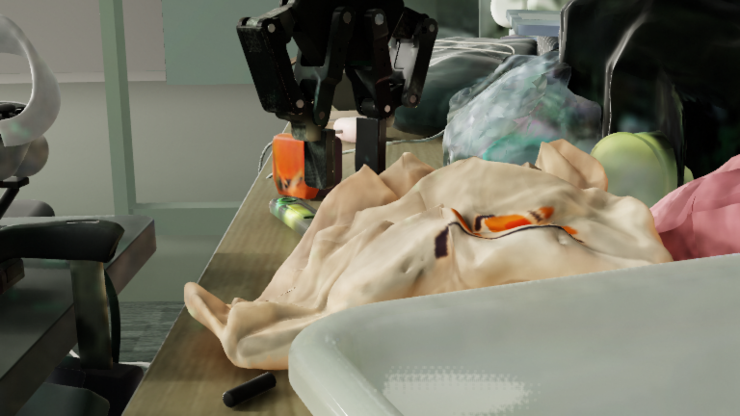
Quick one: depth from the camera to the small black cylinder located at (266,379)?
Somewhere near 491 millimetres.

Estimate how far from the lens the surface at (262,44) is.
Depth: 597 millimetres.

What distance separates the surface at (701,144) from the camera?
The depth is 783 millimetres.

